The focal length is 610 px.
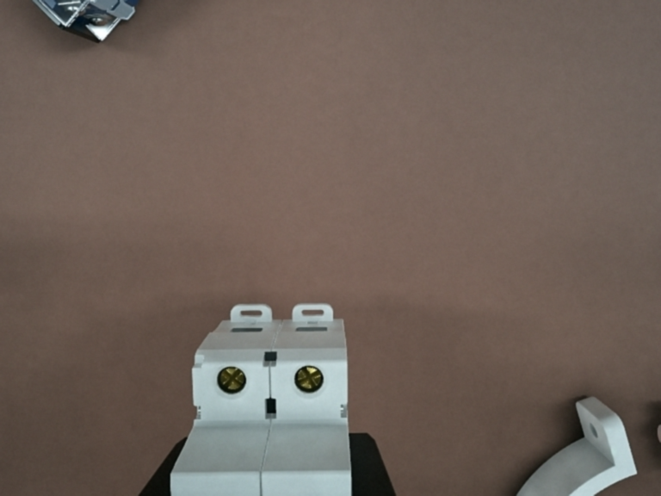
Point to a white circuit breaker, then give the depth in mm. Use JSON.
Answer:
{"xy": [267, 368], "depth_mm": 143}

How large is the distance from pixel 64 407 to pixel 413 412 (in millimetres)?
136

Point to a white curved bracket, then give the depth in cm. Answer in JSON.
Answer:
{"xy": [591, 455], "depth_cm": 23.1}

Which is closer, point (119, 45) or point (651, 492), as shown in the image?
point (119, 45)

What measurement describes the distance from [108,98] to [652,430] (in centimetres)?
24.5

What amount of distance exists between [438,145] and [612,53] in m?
0.071

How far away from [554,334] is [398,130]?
0.100m

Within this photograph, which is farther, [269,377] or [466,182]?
[466,182]

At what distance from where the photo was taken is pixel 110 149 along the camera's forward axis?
22.6 centimetres

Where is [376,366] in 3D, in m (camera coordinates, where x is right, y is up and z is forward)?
(0.018, -0.046, 0.239)

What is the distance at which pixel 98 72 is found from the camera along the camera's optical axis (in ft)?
0.728

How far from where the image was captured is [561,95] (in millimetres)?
226

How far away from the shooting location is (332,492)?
12.3 cm

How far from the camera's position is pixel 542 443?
0.244 meters

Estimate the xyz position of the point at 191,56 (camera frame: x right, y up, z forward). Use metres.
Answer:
(-0.050, 0.069, 0.222)

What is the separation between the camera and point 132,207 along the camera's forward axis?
229 mm

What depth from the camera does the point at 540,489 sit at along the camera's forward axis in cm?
23.4

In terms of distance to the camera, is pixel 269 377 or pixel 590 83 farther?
pixel 590 83

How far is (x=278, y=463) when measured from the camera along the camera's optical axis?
12.6cm
